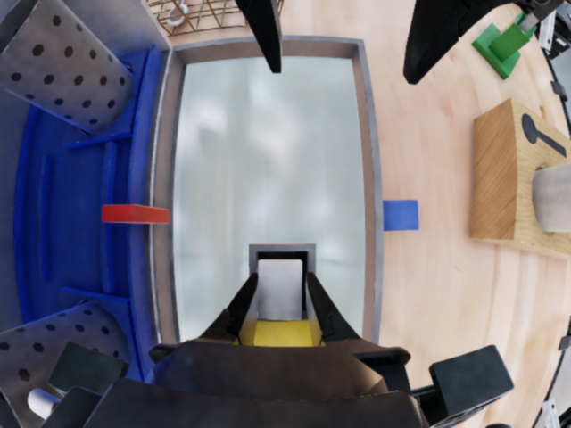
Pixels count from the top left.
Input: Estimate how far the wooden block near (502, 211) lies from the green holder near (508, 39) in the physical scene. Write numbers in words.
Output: Two hundred twenty-four millimetres.
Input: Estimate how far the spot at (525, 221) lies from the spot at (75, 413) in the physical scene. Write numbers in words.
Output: Two hundred sixty-one millimetres.
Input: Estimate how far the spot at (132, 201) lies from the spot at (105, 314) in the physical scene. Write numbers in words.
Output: Eighty-three millimetres.
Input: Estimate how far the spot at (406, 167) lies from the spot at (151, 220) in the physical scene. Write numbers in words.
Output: Two hundred seven millimetres.
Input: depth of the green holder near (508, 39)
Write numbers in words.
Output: One hundred seventy-four millimetres.
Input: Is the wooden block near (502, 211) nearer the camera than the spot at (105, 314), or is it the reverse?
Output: The spot at (105, 314).
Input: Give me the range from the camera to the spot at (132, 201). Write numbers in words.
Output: One hundred forty-two millimetres.
